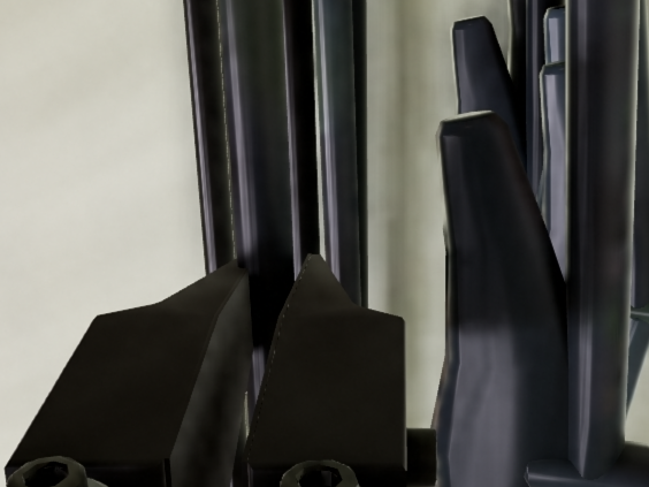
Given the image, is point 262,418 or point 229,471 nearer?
point 262,418

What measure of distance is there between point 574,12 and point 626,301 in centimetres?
3.4

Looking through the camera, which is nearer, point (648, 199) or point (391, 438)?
point (391, 438)

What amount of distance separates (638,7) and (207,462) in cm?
6.1

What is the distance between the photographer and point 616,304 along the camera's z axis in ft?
0.374

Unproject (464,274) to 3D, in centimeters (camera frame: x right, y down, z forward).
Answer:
(1.6, 0.4, 12.0)

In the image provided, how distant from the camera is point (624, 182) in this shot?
10.8 centimetres

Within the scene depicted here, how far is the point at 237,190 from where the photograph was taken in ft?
0.404

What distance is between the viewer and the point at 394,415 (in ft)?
0.285

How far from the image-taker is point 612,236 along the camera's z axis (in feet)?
0.362

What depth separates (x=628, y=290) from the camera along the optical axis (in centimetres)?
11.5

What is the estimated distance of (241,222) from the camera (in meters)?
0.125

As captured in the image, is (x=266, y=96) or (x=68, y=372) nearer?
(x=68, y=372)

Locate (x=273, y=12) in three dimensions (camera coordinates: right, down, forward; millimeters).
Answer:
(-6, -25, 113)

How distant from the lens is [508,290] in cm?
11.8

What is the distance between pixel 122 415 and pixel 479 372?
0.050m

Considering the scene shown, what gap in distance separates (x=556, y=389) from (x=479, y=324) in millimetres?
12
